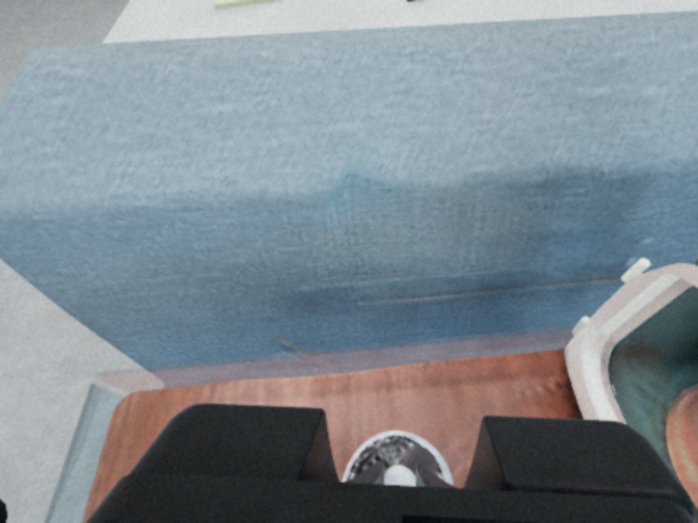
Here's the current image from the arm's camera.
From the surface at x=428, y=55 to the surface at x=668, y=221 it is 0.247 metres.
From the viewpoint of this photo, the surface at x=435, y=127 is 0.263 metres away.
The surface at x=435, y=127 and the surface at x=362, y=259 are 0.122 metres apart.
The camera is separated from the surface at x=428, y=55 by 0.264 metres.
